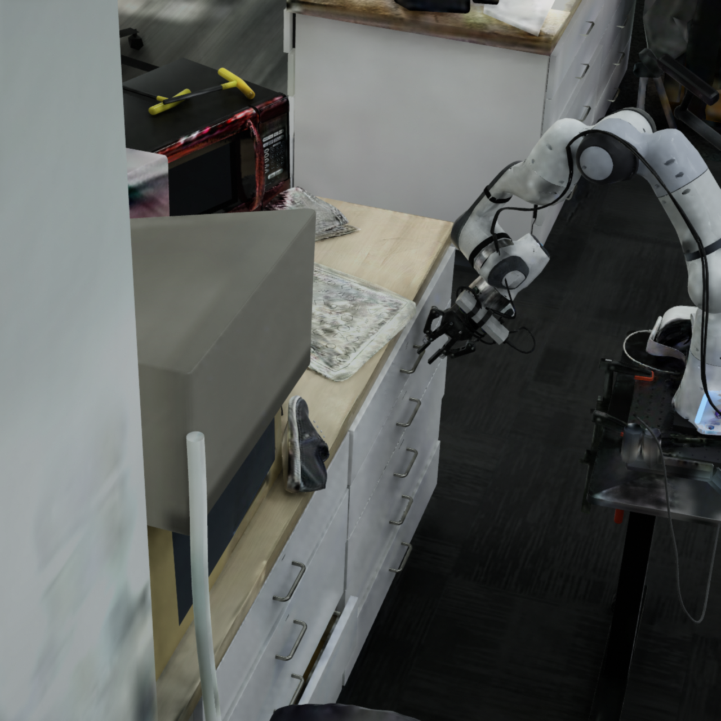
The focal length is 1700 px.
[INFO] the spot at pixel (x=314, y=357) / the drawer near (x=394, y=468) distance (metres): 0.46
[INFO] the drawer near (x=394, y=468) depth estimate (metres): 3.84
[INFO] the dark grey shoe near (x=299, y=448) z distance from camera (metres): 3.15
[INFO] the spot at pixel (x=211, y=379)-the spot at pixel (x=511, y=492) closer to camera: spot at pixel (x=211, y=379)
